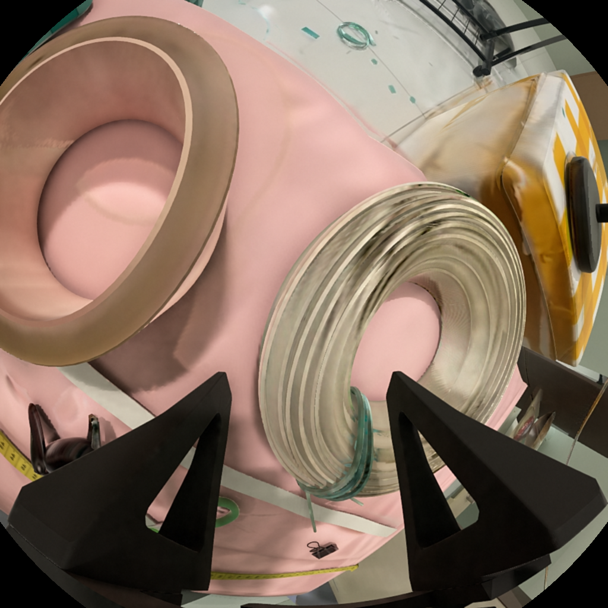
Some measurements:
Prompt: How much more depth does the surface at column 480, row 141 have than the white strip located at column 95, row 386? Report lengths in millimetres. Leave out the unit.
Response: 96

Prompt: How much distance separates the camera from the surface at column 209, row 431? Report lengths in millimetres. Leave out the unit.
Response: 74

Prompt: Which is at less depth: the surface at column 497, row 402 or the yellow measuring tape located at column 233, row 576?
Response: surface at column 497, row 402

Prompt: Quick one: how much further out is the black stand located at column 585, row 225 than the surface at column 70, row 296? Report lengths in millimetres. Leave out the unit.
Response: 30

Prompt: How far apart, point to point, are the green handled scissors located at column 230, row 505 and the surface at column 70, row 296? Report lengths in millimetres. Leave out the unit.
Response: 137

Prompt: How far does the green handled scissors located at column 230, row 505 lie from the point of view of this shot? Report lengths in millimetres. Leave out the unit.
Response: 114

